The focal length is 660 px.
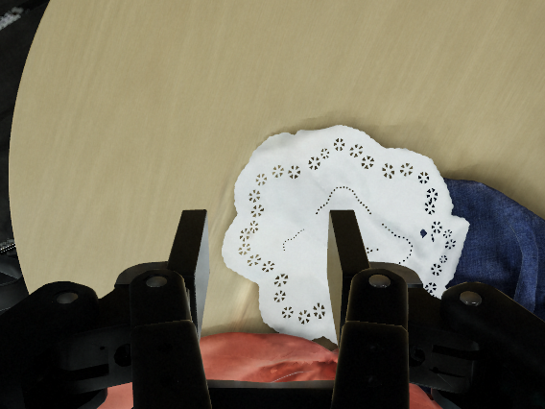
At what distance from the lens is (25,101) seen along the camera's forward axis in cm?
60.1

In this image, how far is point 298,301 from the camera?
67.6 cm

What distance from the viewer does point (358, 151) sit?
596 mm

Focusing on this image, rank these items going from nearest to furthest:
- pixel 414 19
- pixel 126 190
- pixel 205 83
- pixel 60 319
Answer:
pixel 60 319 < pixel 414 19 < pixel 205 83 < pixel 126 190

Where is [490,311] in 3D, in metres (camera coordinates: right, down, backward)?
(0.044, 0.021, -0.134)

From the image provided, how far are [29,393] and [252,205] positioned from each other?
499 millimetres

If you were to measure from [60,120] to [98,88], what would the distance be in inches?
1.96

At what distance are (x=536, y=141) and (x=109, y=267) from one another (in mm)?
430

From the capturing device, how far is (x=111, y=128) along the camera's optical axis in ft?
2.00

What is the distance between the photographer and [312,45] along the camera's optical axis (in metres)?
0.56

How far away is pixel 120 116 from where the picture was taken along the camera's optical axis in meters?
0.60

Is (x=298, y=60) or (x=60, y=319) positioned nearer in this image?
(x=60, y=319)

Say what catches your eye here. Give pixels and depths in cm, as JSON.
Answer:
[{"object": "white scalloped paper placemat", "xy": [307, 263], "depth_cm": 64.7}]

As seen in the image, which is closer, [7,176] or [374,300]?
[374,300]

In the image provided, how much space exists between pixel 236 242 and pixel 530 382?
0.54 m

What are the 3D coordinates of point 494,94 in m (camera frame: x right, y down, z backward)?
(0.191, -0.095, -0.574)

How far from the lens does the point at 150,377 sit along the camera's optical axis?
0.11 meters

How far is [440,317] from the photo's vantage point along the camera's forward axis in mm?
141
